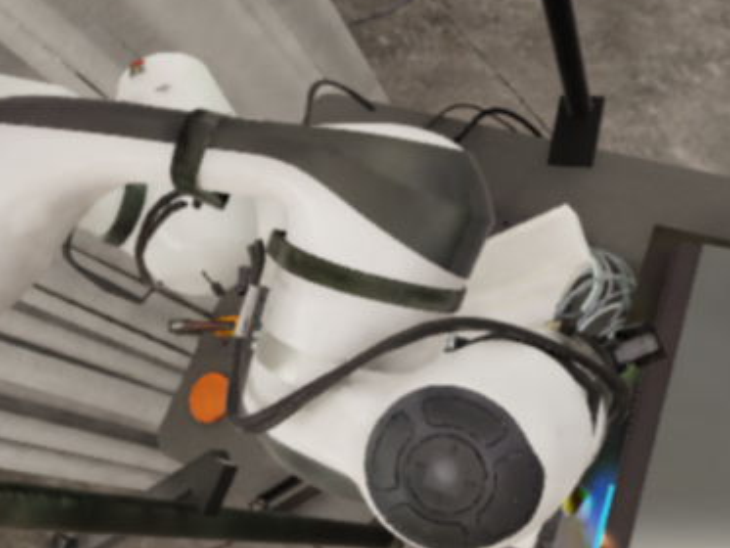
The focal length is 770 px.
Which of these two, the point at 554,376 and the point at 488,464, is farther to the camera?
the point at 554,376

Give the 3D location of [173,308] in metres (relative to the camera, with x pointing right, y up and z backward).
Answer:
(-0.428, -0.076, -1.744)

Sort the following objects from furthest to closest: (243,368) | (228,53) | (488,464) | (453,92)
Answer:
1. (453,92)
2. (228,53)
3. (243,368)
4. (488,464)

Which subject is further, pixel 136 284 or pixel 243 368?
pixel 136 284

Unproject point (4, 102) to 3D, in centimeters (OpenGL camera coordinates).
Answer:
(-17.0, 8.1, -37.1)

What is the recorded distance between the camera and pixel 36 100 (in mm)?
371

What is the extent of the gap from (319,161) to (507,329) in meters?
0.12

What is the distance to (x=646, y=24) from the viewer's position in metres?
2.05

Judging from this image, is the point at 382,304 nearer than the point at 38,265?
Yes

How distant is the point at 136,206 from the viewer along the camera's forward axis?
2.120 ft

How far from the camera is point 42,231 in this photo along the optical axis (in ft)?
1.26

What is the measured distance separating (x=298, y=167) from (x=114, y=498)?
288 millimetres

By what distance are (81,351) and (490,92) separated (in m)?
1.29

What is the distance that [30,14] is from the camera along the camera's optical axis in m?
1.18

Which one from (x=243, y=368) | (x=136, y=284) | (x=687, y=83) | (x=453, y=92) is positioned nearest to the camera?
(x=243, y=368)

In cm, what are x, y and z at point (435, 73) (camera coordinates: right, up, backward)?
(20.8, 58.9, -224.7)

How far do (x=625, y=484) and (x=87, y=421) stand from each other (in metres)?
1.36

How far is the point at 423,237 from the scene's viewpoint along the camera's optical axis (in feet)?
1.15

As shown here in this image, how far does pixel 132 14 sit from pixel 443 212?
48.76 inches

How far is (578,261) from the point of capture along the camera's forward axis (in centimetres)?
44.8

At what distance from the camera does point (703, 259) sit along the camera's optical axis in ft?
2.56

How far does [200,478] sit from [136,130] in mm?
335

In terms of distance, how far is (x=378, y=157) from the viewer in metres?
0.35
